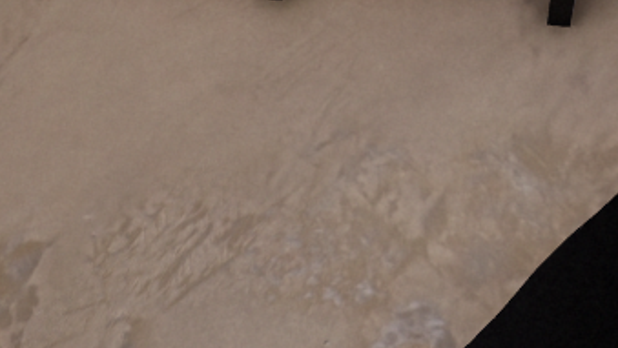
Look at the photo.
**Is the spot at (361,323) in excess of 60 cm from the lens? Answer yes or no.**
No

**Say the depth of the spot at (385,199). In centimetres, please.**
Approximately 28.1 cm

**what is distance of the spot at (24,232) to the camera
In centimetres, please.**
Approximately 32.4 cm

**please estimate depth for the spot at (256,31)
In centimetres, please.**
Approximately 34.0 cm

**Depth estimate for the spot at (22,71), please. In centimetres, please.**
Approximately 38.0 cm

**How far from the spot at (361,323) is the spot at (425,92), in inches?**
Approximately 4.6 in

